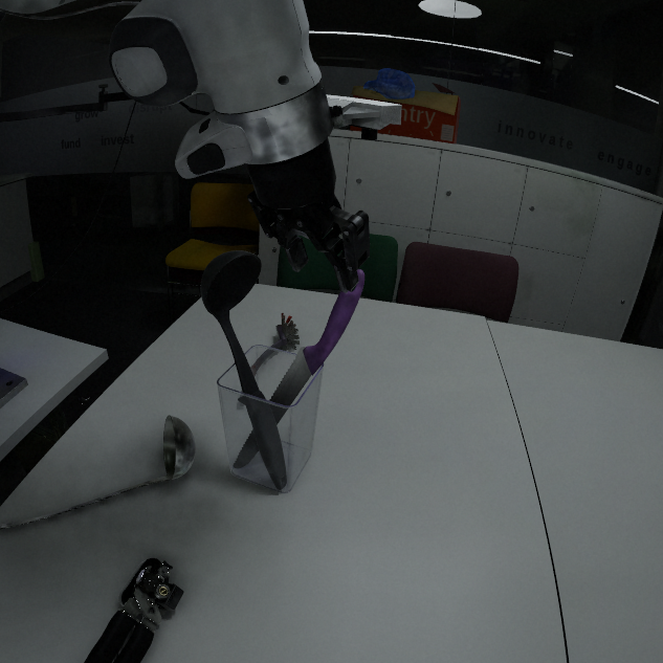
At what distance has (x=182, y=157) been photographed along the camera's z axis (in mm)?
282

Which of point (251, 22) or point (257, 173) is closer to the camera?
point (251, 22)

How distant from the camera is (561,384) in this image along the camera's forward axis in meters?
0.788

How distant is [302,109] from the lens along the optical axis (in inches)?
10.21

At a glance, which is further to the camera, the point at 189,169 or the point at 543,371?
the point at 543,371

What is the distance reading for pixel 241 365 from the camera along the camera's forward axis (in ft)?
1.636

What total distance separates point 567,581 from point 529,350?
614 millimetres

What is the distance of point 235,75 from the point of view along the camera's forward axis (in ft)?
0.759

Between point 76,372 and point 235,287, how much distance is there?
0.417 m

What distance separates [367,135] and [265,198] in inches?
4.41

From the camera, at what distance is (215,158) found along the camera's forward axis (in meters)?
0.286

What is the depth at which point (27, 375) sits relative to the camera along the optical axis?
2.097ft

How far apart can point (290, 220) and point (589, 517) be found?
58.6 centimetres

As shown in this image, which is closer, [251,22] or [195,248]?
[251,22]

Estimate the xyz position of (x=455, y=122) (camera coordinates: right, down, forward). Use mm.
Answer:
(557, -936, 1598)

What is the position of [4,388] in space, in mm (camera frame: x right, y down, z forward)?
(-599, 110, 574)

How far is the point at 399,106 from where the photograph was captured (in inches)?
12.75

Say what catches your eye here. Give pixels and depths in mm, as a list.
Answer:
- black can opener (157,594): 341 mm
- silver ladle (185,448): 492 mm
- knife (288,393): 526 mm
- black ladle (236,270): 515 mm
- plum chair (442,279): 1571 mm
